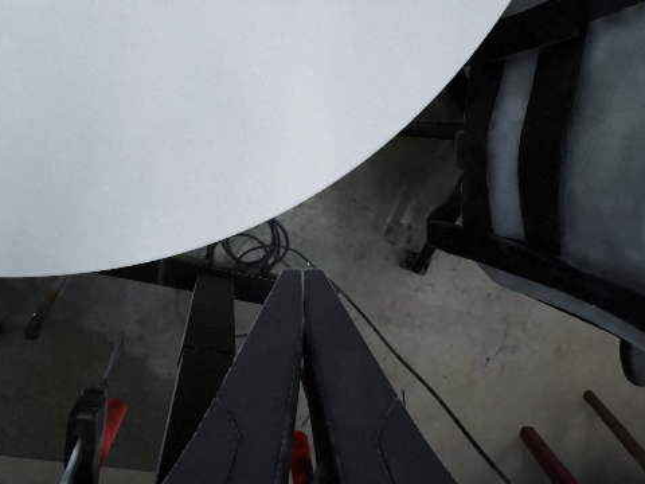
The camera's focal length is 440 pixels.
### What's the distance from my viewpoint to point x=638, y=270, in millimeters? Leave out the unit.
510

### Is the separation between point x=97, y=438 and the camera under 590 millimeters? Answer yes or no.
Yes.

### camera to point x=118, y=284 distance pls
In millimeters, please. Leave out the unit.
1051

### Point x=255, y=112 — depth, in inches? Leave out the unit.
13.4

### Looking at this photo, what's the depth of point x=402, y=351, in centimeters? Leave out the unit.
124.8

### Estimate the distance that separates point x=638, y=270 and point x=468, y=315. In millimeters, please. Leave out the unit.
771

